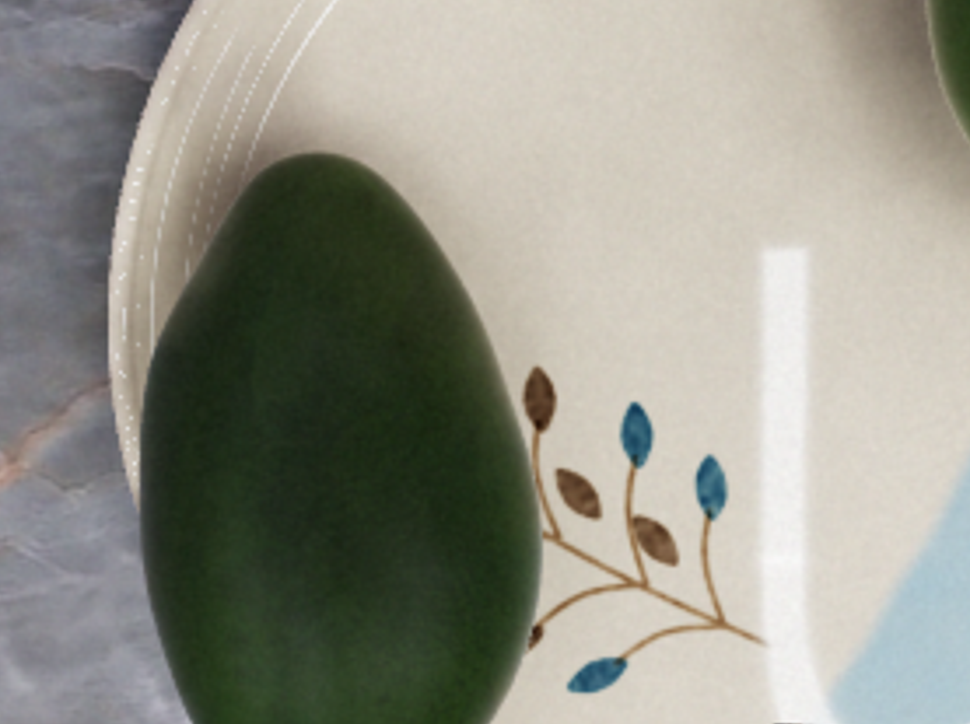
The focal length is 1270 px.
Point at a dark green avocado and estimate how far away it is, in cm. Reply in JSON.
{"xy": [348, 701], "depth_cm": 16.2}
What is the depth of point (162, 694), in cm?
23.5
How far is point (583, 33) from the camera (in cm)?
21.0
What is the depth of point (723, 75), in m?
0.211
